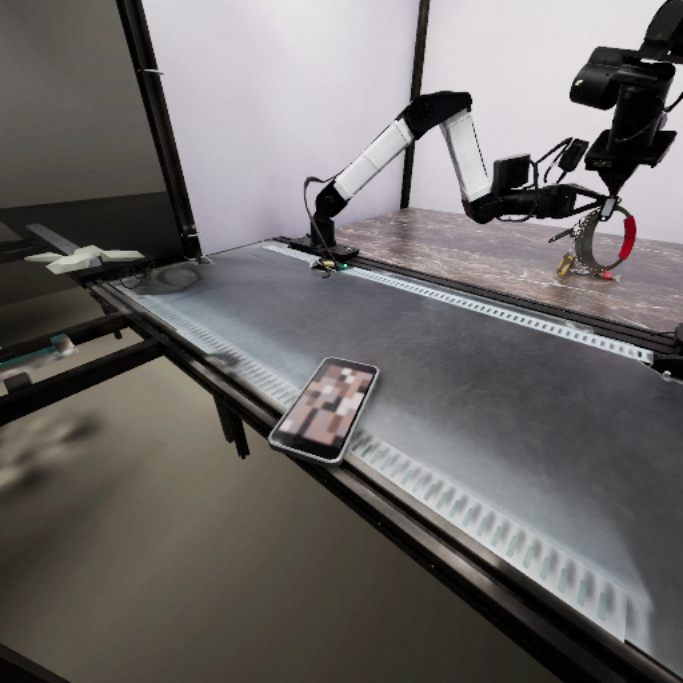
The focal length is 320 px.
Give the depth of the keyring seen at 630,235 relative to the camera. Use centimetres. Reply in plain English.
Answer: Maybe 62.1 centimetres.
Distance of the phone seen at 335,419 from the lens in centimetres? Reply in plain English.
Answer: 32.4 centimetres, roughly.
Pixel 582,246 is how far from the camera in centimetres? Reply in plain English.
Answer: It's 67.0 centimetres away.
Determine whether pixel 622,582 is positioned farther from the camera than pixel 443,438. Answer yes or no.
Answer: no
Does pixel 599,219 appear deeper in the image than pixel 616,272? Answer yes or no.
Answer: no
